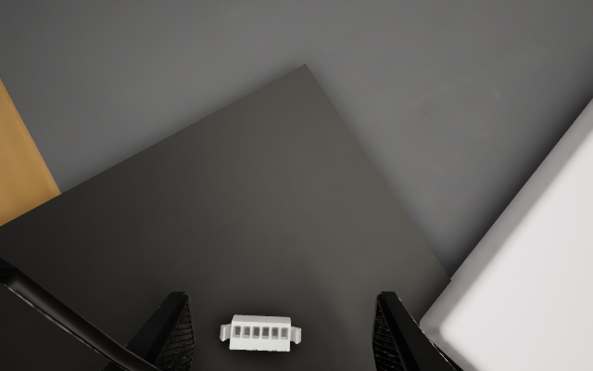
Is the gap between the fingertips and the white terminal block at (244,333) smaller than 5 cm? yes
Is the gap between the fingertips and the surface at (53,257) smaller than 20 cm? yes
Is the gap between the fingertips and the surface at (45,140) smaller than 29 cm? yes
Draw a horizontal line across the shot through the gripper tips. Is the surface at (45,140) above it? yes
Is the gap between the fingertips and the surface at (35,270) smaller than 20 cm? yes
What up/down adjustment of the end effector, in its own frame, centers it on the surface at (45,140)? 3.5 cm up
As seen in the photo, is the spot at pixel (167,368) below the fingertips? yes
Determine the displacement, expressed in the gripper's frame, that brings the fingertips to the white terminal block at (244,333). 1.6 cm left, 2.3 cm down and 1.5 cm forward
